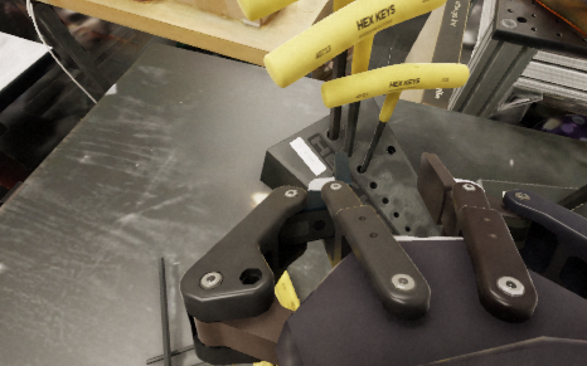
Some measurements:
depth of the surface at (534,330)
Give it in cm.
~6.5 cm.

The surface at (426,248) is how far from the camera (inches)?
~3.6 in.

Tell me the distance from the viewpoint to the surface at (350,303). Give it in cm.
~7.6 cm.

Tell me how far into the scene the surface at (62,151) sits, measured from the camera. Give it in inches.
~14.6 in.

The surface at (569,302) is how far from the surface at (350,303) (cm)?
~5.4 cm.

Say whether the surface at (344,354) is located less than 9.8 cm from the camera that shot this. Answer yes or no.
Yes.

